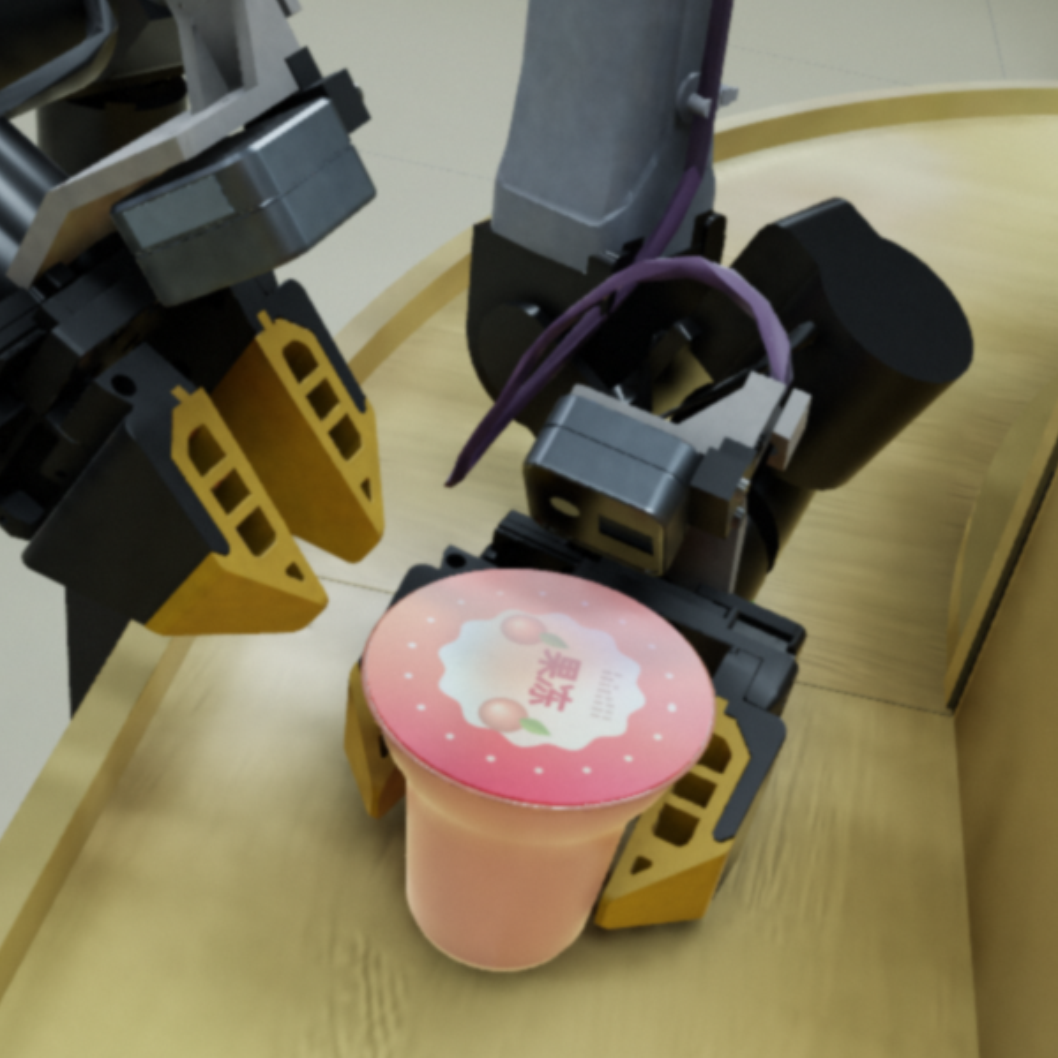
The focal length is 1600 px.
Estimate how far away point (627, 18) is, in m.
0.469
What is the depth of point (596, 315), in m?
0.510
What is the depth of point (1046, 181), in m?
0.965
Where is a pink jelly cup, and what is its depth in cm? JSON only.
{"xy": [500, 721], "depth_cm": 37.9}
